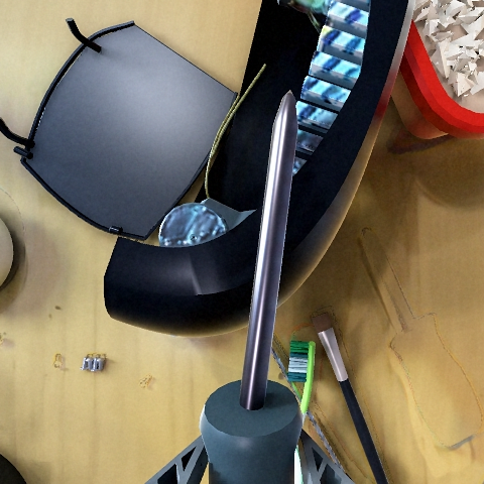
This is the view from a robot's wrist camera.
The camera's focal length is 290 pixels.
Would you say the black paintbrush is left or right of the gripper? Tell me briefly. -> Right, judging by the image.
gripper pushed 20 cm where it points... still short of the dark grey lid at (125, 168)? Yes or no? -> no
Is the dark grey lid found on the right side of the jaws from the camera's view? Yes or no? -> no
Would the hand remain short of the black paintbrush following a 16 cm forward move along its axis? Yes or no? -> no
